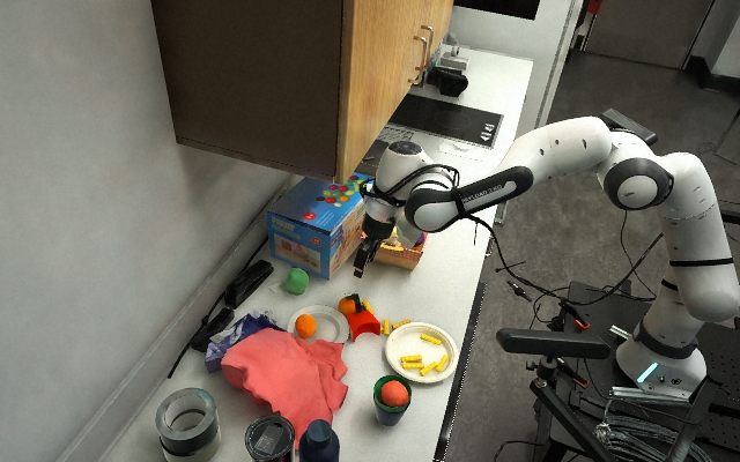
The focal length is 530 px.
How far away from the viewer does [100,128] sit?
2.763 ft

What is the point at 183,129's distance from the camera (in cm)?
102.2

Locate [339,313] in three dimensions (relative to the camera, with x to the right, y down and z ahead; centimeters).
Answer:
(-7.9, 21.3, 137.1)

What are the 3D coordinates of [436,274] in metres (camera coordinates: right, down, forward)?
(0.192, 0.125, 1.538)

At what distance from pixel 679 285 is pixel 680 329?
0.477 feet

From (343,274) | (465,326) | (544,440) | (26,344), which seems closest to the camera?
(26,344)

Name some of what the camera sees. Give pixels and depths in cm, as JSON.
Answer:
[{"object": "white plate", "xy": [411, 343], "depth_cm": 133.5}, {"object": "wooden cabinet", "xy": [382, 50], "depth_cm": 97.6}, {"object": "tape roll", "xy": [211, 424], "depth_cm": 102.9}, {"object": "black elongated block", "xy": [235, 292], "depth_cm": 135.6}, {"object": "pink cloth", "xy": [266, 355], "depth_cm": 116.6}]

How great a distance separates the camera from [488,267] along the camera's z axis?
2870mm

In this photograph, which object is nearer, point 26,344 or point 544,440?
point 26,344

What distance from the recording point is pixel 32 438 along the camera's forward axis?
0.881 metres

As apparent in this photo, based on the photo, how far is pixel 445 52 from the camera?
2.733 m

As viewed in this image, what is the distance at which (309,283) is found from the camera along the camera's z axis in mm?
1471

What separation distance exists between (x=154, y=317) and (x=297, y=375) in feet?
1.085

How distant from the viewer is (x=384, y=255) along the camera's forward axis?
4.987 feet

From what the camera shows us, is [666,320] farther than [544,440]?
No

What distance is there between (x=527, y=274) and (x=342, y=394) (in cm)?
189.6

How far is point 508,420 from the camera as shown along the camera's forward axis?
85.44 inches

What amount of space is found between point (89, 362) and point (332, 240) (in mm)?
635
